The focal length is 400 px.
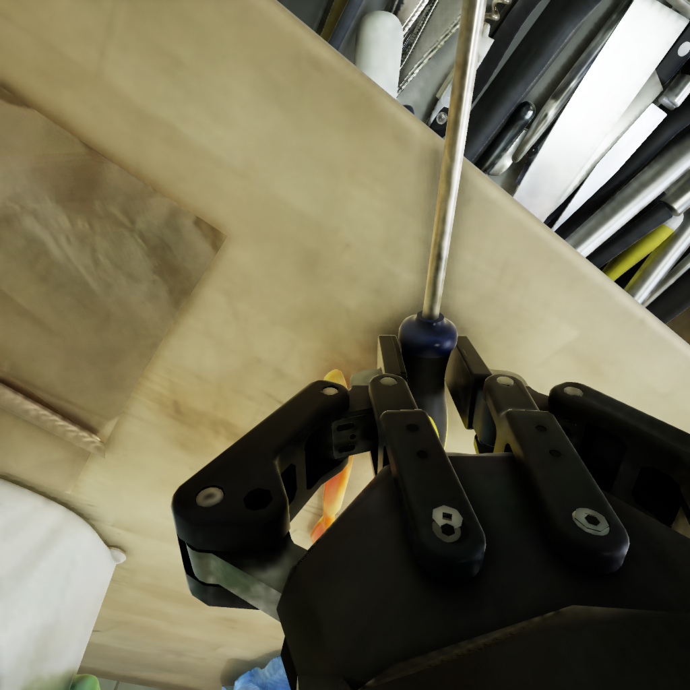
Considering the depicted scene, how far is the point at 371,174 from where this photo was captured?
134 millimetres

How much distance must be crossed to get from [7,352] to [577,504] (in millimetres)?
221

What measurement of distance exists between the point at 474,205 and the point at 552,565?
112 mm

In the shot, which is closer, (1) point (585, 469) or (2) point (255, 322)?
(1) point (585, 469)

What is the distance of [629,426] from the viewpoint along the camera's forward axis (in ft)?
0.34

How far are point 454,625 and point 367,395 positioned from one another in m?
0.07

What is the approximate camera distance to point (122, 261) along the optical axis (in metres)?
0.15

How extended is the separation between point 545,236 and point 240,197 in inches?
4.34

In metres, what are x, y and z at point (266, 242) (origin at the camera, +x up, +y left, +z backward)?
(0.038, 0.029, -0.149)

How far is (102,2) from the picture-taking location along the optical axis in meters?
0.11

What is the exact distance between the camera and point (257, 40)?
11.3 centimetres

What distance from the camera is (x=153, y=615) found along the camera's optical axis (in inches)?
14.20

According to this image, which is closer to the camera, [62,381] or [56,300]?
[56,300]

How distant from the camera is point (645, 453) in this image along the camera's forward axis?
10.0 centimetres

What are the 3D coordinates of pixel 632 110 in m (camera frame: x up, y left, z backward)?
(0.159, -0.195, -0.272)

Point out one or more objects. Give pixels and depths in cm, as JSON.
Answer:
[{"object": "silver utensil", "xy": [596, 229], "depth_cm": 29.6}, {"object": "steel handled utensil", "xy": [682, 201], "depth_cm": 28.7}, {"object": "knife", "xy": [615, 157], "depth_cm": 28.6}, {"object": "screwdriver", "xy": [418, 348], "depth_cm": 14.5}]

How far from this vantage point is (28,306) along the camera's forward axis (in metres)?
0.16

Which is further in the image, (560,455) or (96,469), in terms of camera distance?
(96,469)
